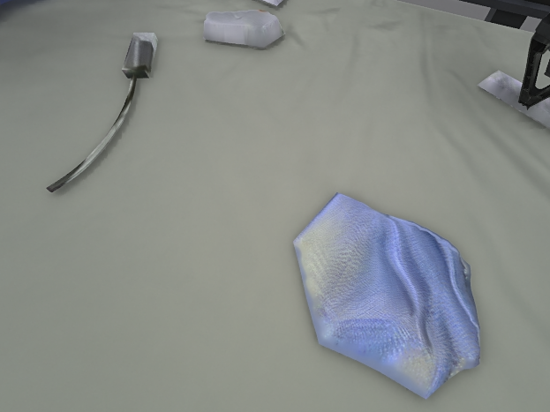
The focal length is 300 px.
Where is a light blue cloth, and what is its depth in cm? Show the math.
Location: (370, 305)
Edge pixels: (294, 244), (480, 341)
Size in pixels = √((480 − 294)² + (341 − 244)²) = 210 px
Physical size ≈ 15.5 cm
Distance = focal length × physical size / size in pixels = 300 × 15.5 / 210 = 22.1 cm
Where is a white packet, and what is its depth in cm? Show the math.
Location: (227, 29)
Edge pixels: (204, 28), (282, 28)
Size in pixels = 282 − 204 = 78 px
Physical size ≈ 9.9 cm
Distance = focal length × physical size / size in pixels = 300 × 9.9 / 78 = 38.1 cm
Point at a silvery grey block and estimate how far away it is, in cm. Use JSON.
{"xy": [495, 85], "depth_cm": 35.7}
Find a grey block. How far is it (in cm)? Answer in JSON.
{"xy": [139, 48], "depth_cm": 35.8}
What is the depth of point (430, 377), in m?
0.198
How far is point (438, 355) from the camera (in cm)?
20.4
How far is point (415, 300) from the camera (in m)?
0.221
